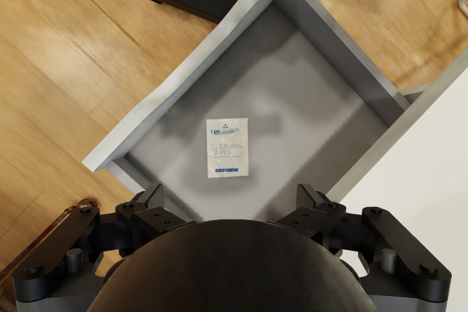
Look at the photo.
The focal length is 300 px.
Vertical direction from the tool axis to the point at [462, 215] in wrist view	Down.
Vertical direction from the tool axis to the point at [247, 96] in wrist view	Up.
Vertical direction from the tool axis to the point at [331, 108] in wrist view	Up.
lateral correction for the point at [247, 96]	Right.
forward gap from the jaw tips along the gripper's axis to the point at [462, 215]	10.4 centimeters.
claw tip to the small cleaning wipe sachet distance	21.9 centimeters.
